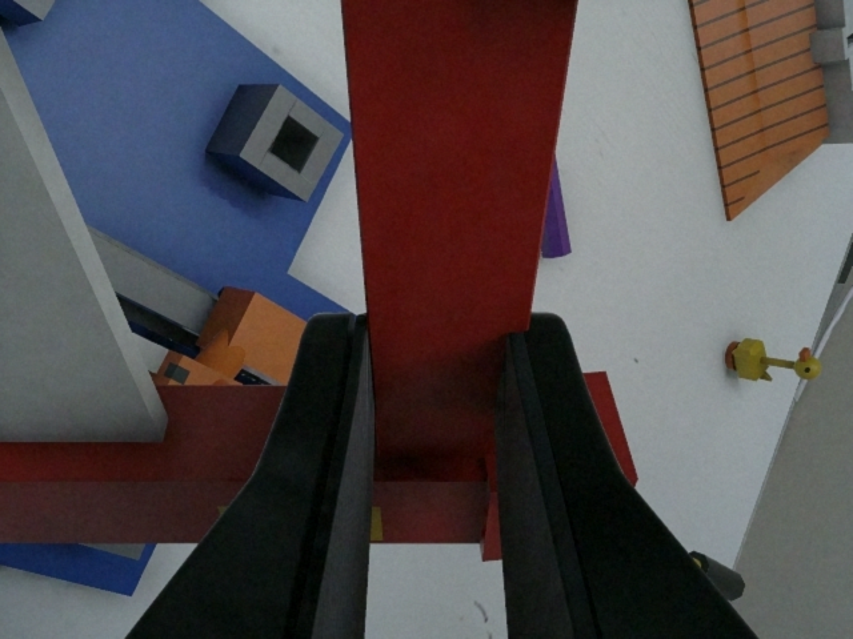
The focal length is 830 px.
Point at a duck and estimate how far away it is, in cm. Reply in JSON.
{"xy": [748, 361], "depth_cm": 52.0}
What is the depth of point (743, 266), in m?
0.536
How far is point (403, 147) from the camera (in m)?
0.074
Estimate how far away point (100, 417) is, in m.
0.112
